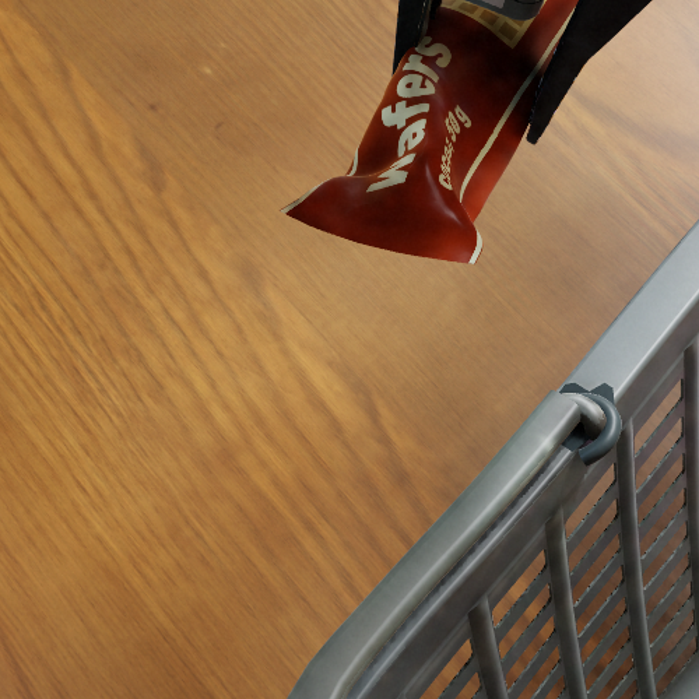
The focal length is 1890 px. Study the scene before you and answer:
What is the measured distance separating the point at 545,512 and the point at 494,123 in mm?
113

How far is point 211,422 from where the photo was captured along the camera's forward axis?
87.2 centimetres

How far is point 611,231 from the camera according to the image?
0.904 meters

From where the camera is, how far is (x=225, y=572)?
0.832 m

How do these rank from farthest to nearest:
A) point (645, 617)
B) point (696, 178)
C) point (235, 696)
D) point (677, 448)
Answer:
point (696, 178) > point (235, 696) > point (645, 617) > point (677, 448)

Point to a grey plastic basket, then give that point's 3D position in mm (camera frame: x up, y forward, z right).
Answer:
[439,585], at (-65, 521, 25)

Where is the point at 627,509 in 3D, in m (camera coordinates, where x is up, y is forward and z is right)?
(-0.051, 0.598, 0.088)

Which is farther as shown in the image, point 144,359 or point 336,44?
point 336,44

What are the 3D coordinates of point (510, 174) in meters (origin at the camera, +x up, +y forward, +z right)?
(0.086, 0.928, 0.079)

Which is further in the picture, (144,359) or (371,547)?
(144,359)

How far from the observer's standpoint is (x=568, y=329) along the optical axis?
2.882 ft

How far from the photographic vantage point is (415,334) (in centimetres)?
88.6

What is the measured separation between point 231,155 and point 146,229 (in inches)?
2.34

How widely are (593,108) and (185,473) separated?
0.278m

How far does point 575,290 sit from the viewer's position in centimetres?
88.9

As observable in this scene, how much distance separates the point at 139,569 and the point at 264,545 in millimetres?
57

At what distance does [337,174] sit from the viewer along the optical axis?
93.9cm

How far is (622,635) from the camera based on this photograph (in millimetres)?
797
